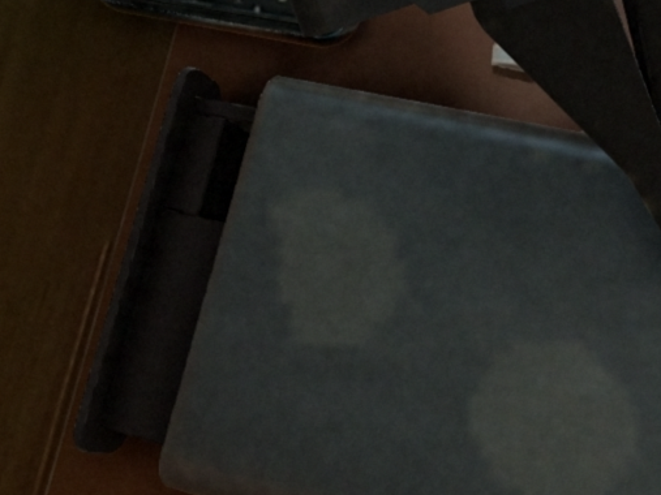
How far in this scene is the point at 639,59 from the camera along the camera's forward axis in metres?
0.224

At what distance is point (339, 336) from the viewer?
254mm

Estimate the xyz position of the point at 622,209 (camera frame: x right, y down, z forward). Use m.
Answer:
(0.060, -0.008, 0.240)

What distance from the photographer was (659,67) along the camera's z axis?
186 mm

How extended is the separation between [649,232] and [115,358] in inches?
4.87

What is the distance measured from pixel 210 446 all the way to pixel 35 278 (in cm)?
8.1

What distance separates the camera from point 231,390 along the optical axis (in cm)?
25.9

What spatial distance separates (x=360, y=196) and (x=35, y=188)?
10.3 cm

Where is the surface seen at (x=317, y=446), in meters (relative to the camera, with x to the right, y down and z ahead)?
(-0.003, 0.041, 0.251)

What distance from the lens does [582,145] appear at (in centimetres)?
24.5

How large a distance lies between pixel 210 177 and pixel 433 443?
83mm

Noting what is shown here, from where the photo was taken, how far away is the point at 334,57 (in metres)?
0.295

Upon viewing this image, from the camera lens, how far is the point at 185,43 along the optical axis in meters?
0.308

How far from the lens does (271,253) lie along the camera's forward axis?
26.1 centimetres

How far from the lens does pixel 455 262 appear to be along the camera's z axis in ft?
0.815

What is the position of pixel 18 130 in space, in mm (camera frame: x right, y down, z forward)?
(-83, -31, 321)
